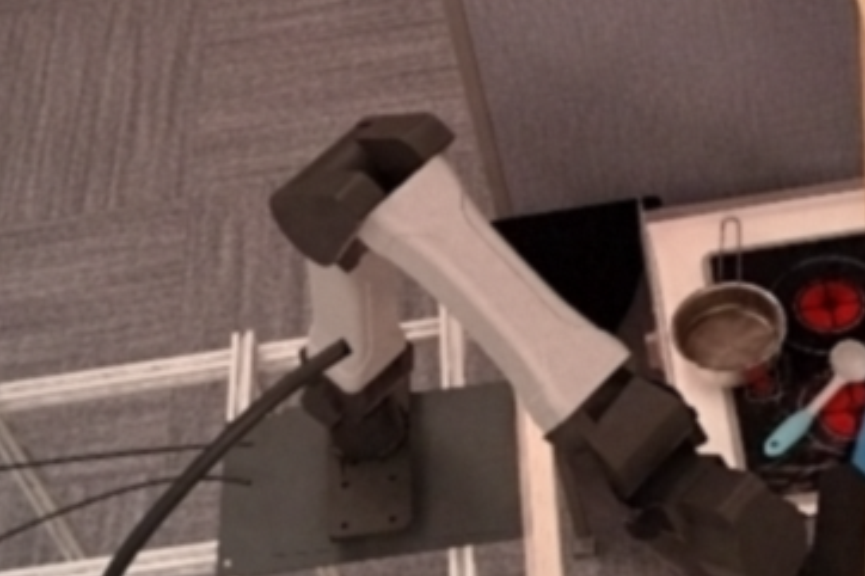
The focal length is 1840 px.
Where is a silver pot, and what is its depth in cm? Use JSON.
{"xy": [749, 319], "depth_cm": 160.5}
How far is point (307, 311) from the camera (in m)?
2.566
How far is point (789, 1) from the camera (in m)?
1.632
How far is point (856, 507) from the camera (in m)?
1.182
